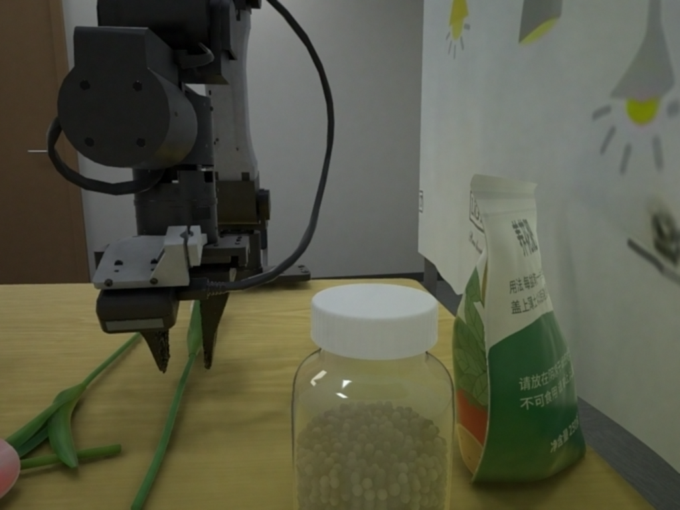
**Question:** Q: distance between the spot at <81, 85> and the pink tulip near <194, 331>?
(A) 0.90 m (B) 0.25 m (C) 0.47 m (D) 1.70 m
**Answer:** B

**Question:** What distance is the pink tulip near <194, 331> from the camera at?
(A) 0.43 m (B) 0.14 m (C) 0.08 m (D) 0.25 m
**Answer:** A

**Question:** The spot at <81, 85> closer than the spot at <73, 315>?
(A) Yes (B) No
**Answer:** A

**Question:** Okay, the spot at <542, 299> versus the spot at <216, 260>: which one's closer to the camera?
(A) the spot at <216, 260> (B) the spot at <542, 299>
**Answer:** B

